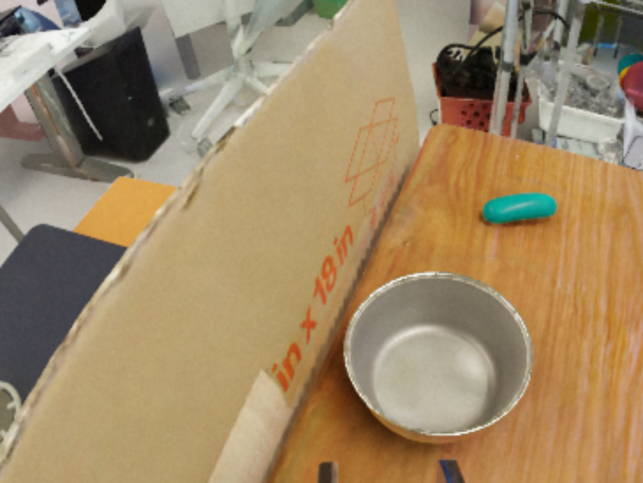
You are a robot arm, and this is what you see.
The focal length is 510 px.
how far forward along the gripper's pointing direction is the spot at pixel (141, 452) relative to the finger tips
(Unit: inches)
1.8 in.
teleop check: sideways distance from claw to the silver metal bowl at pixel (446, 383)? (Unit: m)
0.056 m to the right.
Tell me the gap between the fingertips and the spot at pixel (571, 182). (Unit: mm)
397 mm.
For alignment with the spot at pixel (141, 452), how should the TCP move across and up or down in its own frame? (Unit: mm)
116 mm to the left / 16 mm down.
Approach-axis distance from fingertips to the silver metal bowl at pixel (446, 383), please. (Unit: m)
0.158 m.
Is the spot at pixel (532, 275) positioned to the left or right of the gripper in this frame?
Right.
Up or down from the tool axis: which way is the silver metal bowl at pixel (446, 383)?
Down.
